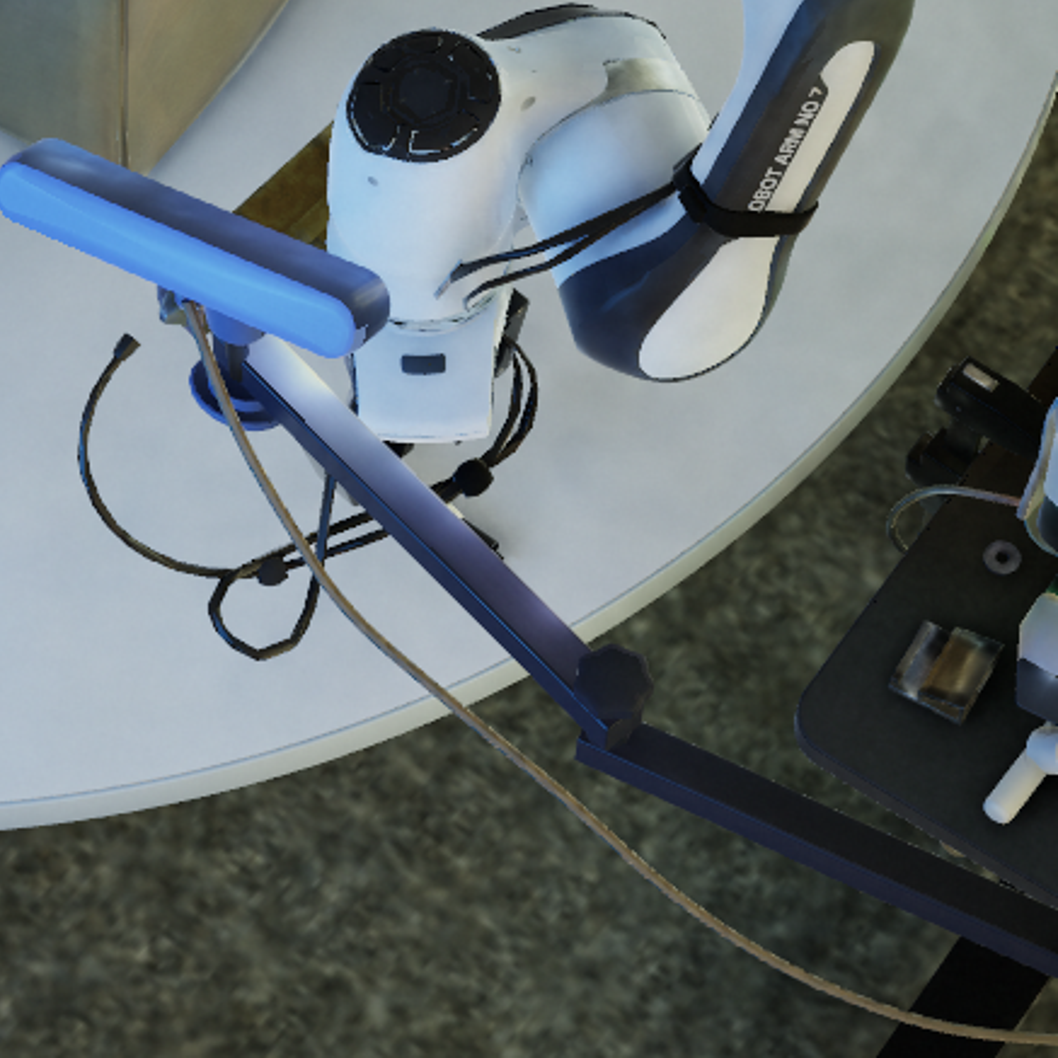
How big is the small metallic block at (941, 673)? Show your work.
True size ≈ 4.5 cm
Endpoints: (924, 706), (965, 629)
Size in the image = √((965 - 924)² + (706 - 629)²) = 87 px
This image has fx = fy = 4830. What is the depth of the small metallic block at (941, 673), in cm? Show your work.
Depth = focal length · true size / size in the image = 4830 · 4.5 / 87 = 249.8 cm
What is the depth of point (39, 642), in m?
2.481
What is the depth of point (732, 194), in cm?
213.1
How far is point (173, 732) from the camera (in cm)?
245.8
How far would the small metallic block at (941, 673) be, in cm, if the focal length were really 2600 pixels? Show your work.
Depth = focal length · true size / size in the image = 2600 · 4.5 / 87 = 134.5 cm
